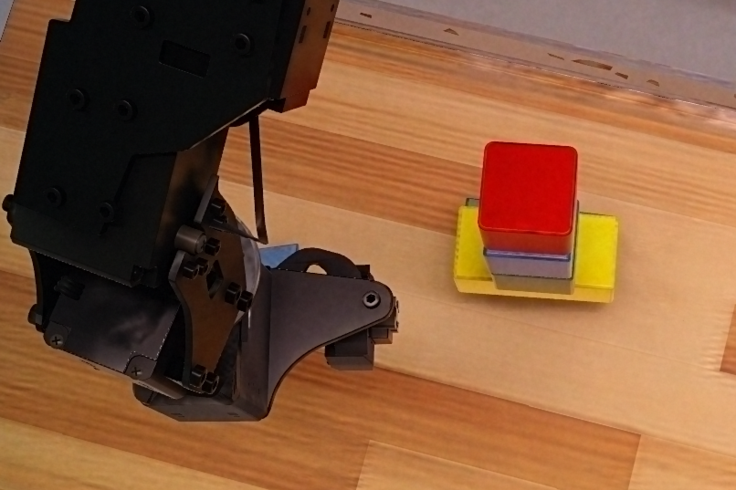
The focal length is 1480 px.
Please report the distance between the lens and the red cube near 536,222. Give it in cm.
=> About 45.5 cm.
How wide is the red cube near 536,222, for grasping purposes? Give it in cm.
=> About 3.0 cm.
